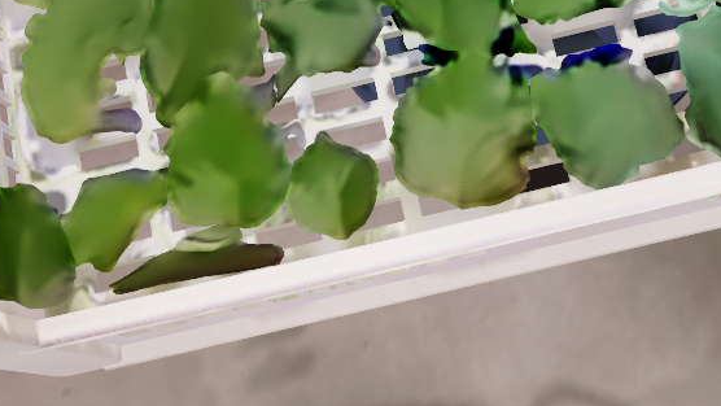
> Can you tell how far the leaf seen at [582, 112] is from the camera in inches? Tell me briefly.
The leaf seen at [582, 112] has a depth from the camera of 18.2 in.
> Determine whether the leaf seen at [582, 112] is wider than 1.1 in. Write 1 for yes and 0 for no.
1
